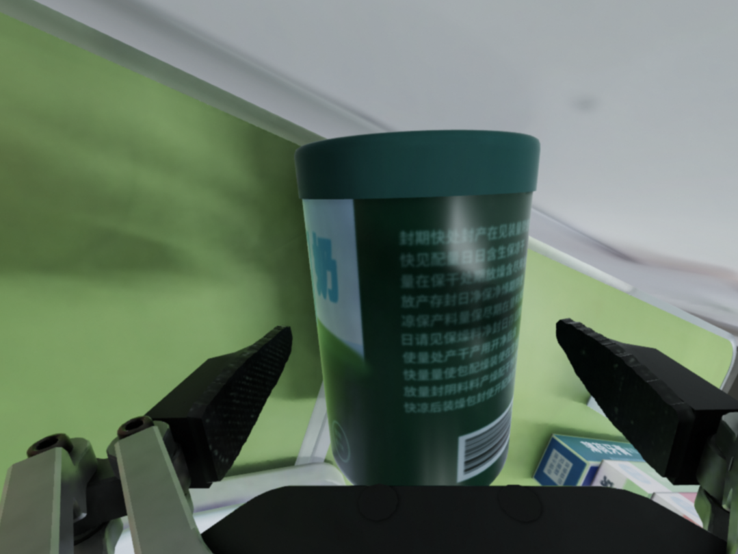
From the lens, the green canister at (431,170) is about 10 centimetres away.
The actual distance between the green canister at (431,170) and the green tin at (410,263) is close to 3 centimetres.
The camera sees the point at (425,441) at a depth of 13 centimetres.
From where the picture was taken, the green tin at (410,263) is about 11 centimetres away.
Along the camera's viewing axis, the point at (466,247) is 11 centimetres out.
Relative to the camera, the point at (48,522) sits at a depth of 4 centimetres.
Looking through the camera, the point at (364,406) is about 13 centimetres away.
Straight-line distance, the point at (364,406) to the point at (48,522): 10 centimetres.
